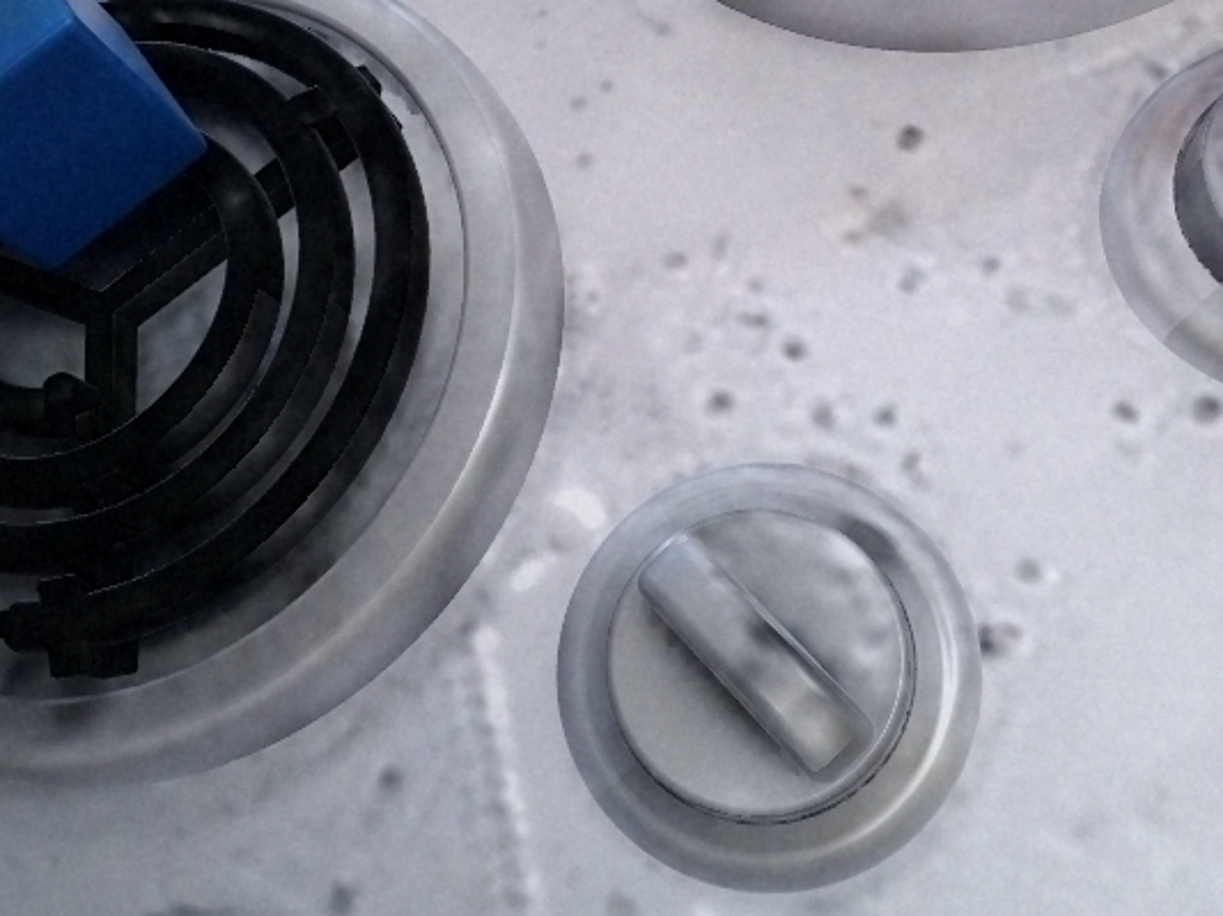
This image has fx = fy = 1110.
true width of the stove knob located at (726, 680) = 3.7 centimeters
range to the stove knob located at (726, 680) = 12.4 centimeters
